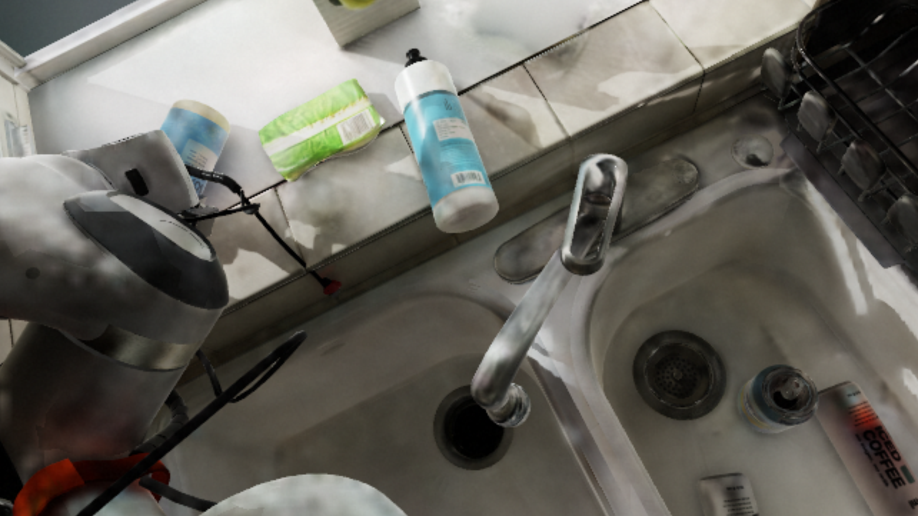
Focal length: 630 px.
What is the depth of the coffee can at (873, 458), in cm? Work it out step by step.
Physical size ≈ 5.9 cm
Edge pixels: (849, 474), (896, 445)
Size in the image = √((896 − 849)² + (474 − 445)²) = 55 px
Distance = focal length × physical size / size in the image = 630 × 5.9 / 55 = 67.6 cm
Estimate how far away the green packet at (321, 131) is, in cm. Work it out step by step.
Physical size ≈ 12.9 cm
Edge pixels: (270, 159), (373, 104)
Size in the image = √((373 − 270)² + (159 − 104)²) = 117 px
Distance = focal length × physical size / size in the image = 630 × 12.9 / 117 = 69.5 cm
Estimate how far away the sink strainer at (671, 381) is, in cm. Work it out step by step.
Physical size ≈ 8.3 cm
Edge pixels: (656, 397), (700, 353)
Size in the image = √((700 − 656)² + (397 − 353)²) = 62 px
Distance = focal length × physical size / size in the image = 630 × 8.3 / 62 = 84.3 cm
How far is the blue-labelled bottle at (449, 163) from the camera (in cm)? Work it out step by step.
Physical size ≈ 18.2 cm
Edge pixels: (416, 63), (472, 229)
Size in the image = √((472 − 416)² + (229 − 63)²) = 175 px
Distance = focal length × physical size / size in the image = 630 × 18.2 / 175 = 65.5 cm
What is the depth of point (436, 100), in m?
0.628
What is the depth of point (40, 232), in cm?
33.7
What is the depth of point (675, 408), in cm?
80.5
